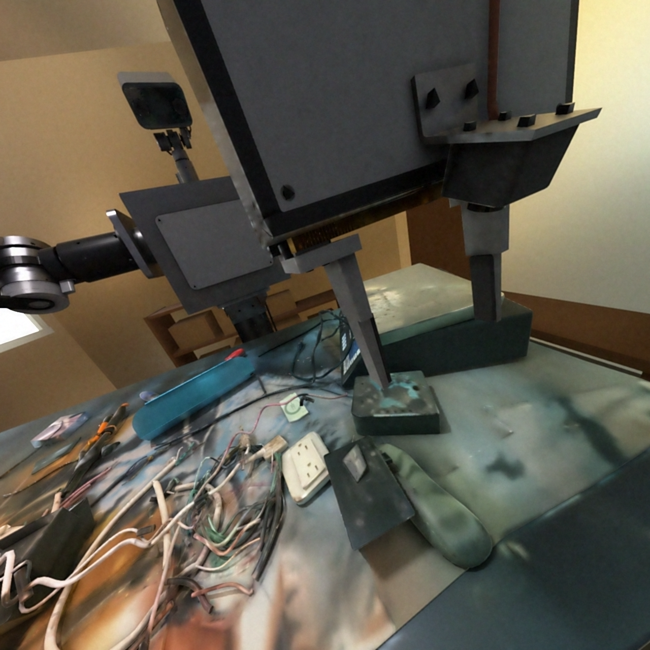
Q1. Estimate the extra distance from the camera to the white electrical outlet @ (304, 461) compared with point (315, 14). (Unit: m) Round it. Number only.
A1. 0.21

Q2. I need to know which of point (493, 126) and the dark grey box @ (418, 410) is farther from the camera.
A2. dark grey box @ (418, 410)

Q3. So how far is the white electrical outlet @ (304, 461) from the dark grey box @ (418, 410) (m)? Round it. Number only.
A3. 0.16

Q4. Could you estimate how far point (371, 524) is from the camera (m)? Round it. Number only.
A4. 0.17

Q5. I'd like the distance from the camera to point (340, 226). (Unit: m) Round it. Number only.
A5. 0.09

Q6. How far does point (24, 576) lie from the point of view of this shot (m)? Round it. Number only.
A6. 0.20

